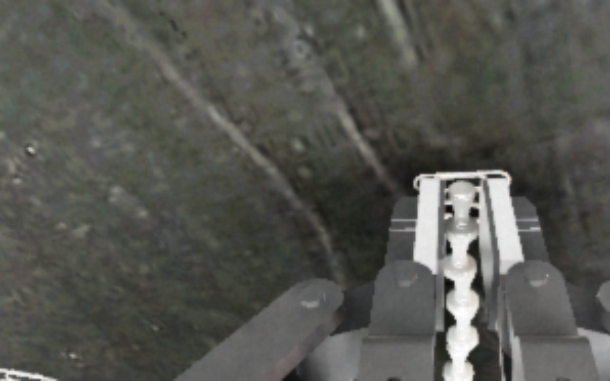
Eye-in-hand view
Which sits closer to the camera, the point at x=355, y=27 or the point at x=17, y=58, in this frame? the point at x=355, y=27
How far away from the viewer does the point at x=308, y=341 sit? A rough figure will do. 11 centimetres
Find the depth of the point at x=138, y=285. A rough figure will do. 22 centimetres
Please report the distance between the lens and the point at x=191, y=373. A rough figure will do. 10 centimetres
